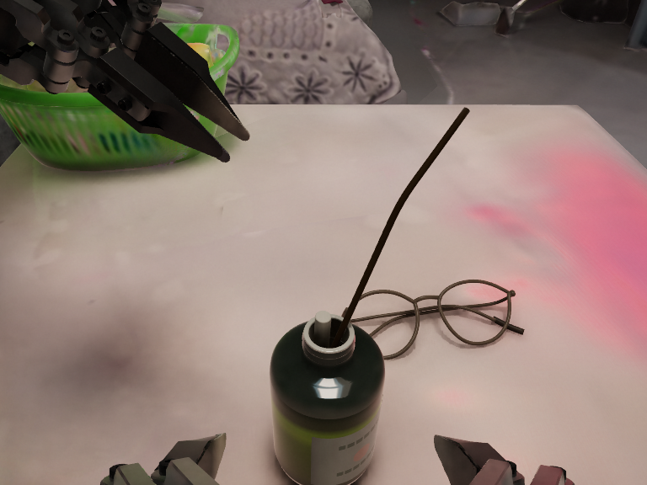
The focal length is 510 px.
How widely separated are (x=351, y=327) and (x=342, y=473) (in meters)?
0.085

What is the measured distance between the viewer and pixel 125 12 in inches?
8.65

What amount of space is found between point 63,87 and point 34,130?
0.354m

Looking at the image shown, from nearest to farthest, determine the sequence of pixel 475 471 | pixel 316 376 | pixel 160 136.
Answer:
pixel 475 471 < pixel 316 376 < pixel 160 136

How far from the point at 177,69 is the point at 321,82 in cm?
104.0

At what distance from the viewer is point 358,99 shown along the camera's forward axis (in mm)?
1241

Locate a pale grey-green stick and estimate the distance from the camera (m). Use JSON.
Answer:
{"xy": [320, 333], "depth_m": 0.247}

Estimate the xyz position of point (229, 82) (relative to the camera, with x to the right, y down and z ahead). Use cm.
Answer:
(-22.1, -37.8, 120.5)

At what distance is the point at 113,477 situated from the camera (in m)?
0.142

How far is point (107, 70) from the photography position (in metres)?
0.199

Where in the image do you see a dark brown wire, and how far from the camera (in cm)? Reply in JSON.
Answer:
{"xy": [414, 182], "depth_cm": 22.7}

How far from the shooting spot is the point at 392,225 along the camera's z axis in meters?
0.230

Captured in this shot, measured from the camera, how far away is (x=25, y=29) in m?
0.184

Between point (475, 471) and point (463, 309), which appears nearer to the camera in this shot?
point (475, 471)

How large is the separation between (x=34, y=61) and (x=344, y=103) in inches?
43.25

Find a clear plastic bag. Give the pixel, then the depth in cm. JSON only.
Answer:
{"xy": [188, 13], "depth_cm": 60.0}

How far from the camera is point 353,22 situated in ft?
3.904

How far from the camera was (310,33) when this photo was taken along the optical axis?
1.172 m

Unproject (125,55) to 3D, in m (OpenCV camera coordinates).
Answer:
(-0.079, -0.075, 0.204)

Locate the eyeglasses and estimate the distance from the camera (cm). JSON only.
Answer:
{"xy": [467, 307], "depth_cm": 39.0}

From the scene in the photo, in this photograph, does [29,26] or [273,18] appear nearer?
[29,26]
